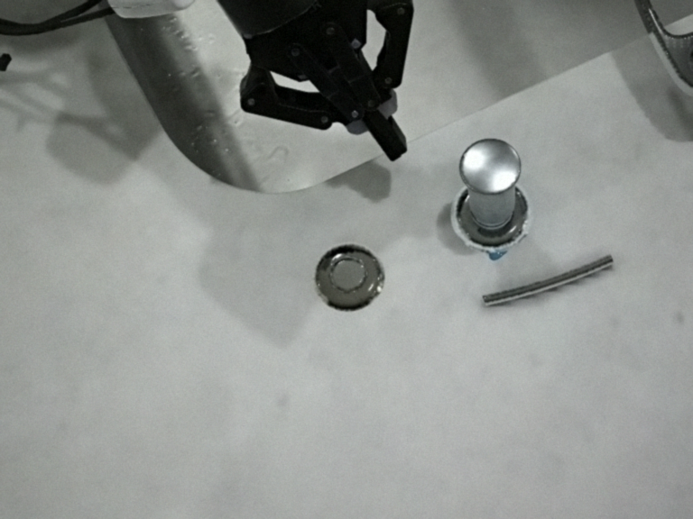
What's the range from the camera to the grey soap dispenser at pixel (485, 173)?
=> 1.57 metres.
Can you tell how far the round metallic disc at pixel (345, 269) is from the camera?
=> 1.63 metres.
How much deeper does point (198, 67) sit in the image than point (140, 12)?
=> 0.47 metres.
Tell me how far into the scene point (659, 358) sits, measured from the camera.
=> 1.60 metres.
